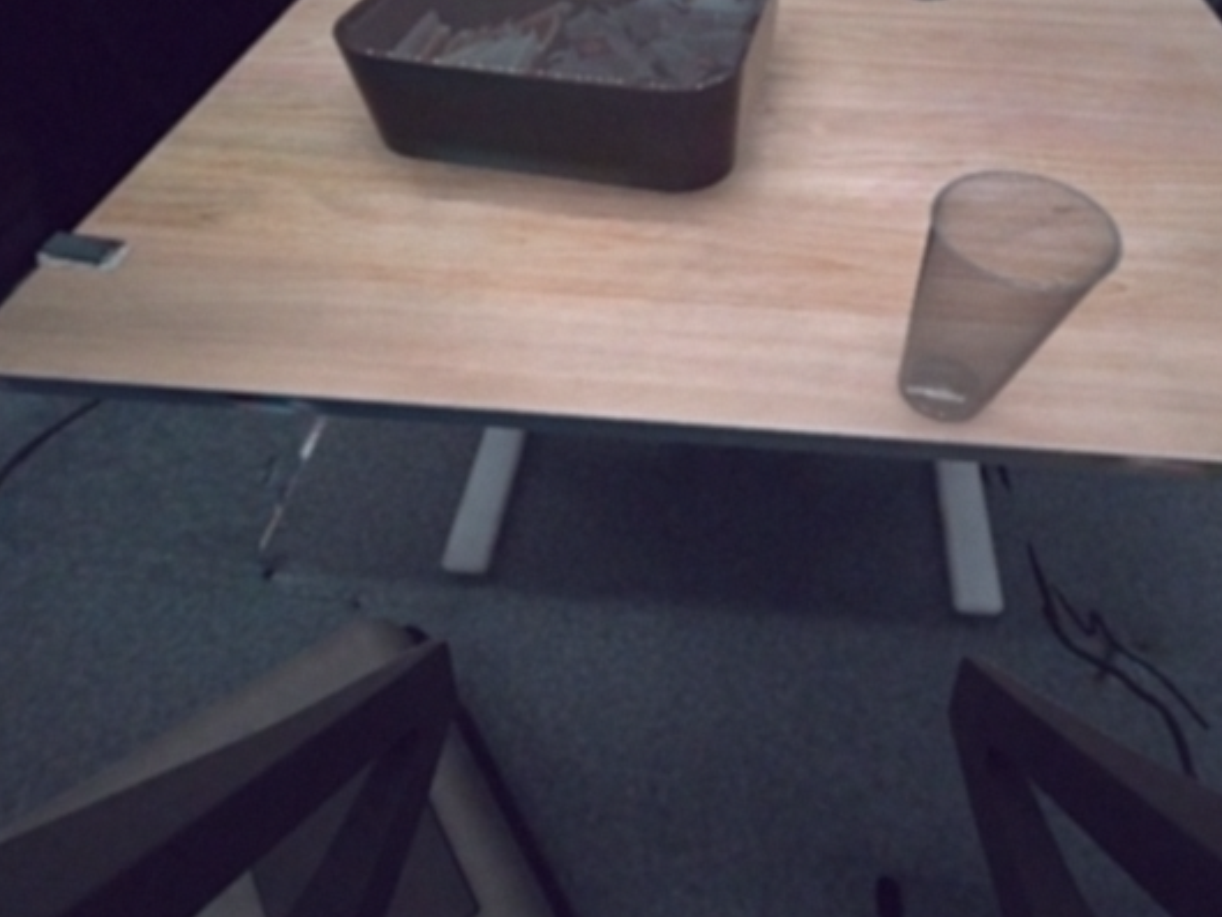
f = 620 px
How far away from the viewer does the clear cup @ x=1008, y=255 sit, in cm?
28.0 cm.
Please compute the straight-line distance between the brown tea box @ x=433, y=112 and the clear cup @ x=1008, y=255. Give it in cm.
34.4 cm.
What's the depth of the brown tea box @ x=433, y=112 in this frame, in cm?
38.4 cm.
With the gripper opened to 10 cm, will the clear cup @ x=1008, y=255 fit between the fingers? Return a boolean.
True
